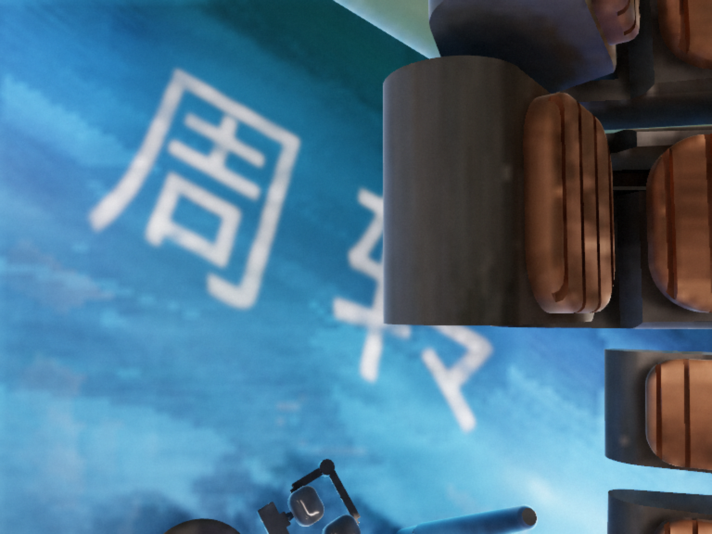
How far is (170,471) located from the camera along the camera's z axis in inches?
5.06

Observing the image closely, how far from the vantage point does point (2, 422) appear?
0.399 feet

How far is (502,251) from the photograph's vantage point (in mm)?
42

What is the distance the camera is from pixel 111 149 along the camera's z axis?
0.530 feet

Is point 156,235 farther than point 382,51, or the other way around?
point 382,51

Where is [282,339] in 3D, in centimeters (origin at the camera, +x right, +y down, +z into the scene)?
(-1.9, 1.9, 15.3)

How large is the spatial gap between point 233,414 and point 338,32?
149 millimetres

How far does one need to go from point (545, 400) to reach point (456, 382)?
0.096 ft

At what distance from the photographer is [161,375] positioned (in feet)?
0.45

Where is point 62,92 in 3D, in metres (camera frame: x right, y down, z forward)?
(-0.082, -0.049, 0.165)

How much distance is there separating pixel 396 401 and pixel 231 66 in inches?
4.69

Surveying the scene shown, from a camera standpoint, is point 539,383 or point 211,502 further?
point 539,383

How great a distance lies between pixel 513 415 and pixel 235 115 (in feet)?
0.40

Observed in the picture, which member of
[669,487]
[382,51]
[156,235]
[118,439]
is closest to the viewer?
[118,439]

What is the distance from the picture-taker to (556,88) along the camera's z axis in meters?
0.06

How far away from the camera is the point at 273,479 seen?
0.14 metres

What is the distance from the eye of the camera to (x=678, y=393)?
98 mm
